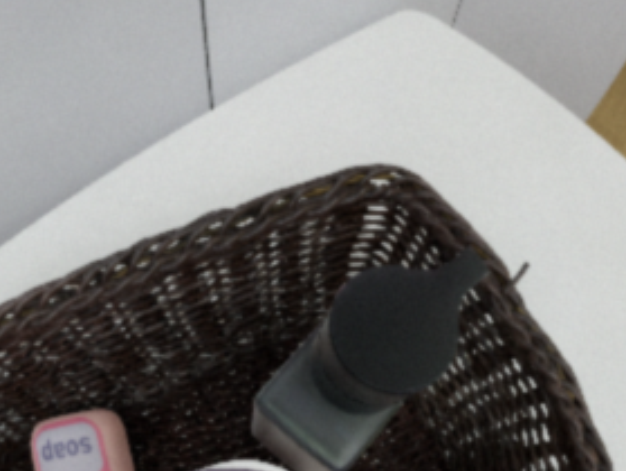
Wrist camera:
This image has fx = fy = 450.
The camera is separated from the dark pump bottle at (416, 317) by 10 cm.
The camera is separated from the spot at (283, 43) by 36 cm.
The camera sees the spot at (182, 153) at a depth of 32 cm.
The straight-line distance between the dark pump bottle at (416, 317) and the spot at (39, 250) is 27 cm.
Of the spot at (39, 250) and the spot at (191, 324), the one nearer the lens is the spot at (191, 324).
